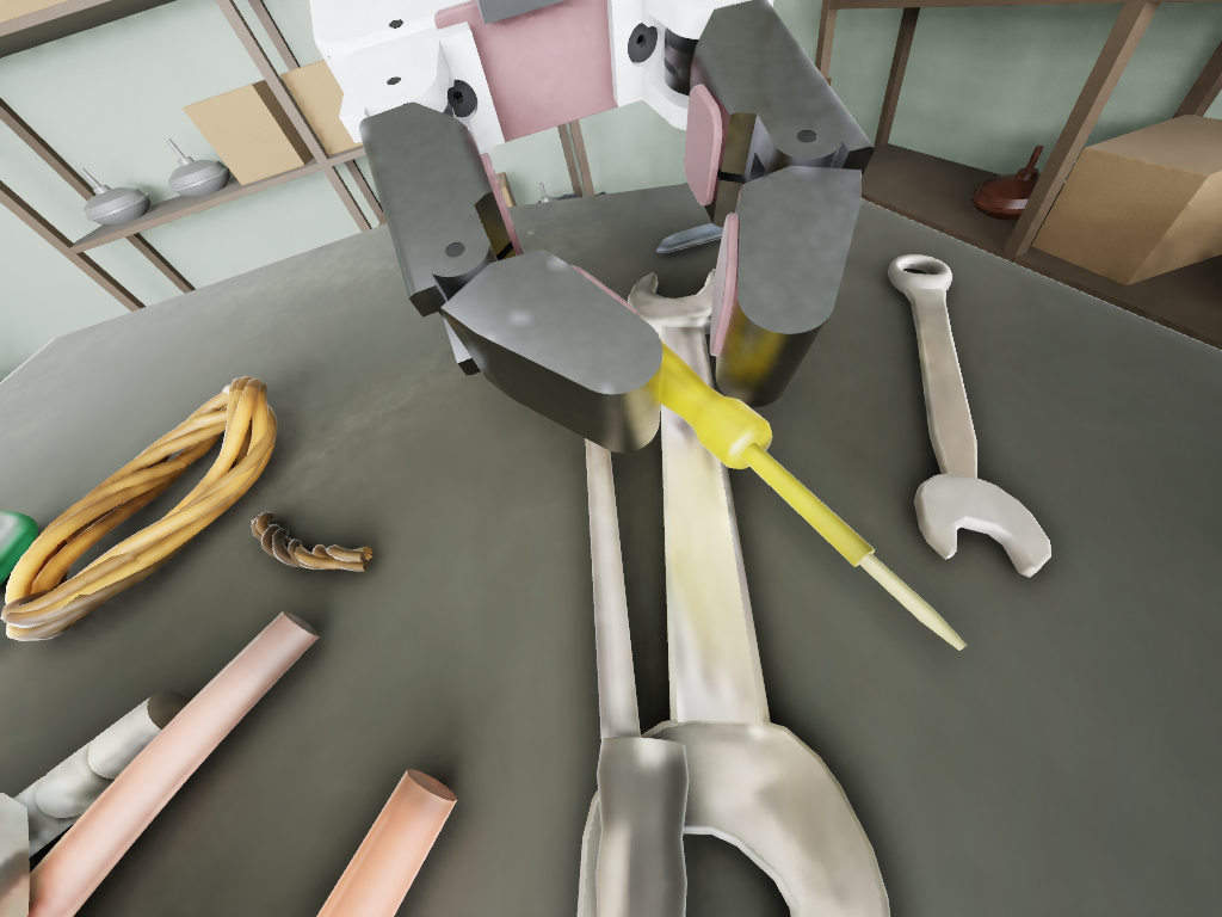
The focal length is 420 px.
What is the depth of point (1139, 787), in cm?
7.4
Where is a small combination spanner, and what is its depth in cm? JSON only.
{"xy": [970, 506], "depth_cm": 10.5}
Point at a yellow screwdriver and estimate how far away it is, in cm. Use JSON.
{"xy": [748, 442], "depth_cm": 10.2}
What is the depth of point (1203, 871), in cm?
6.7
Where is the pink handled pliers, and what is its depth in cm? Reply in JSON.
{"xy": [117, 813], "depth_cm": 9.5}
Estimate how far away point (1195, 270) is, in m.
1.012
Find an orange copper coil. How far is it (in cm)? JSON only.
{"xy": [248, 424], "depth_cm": 17.8}
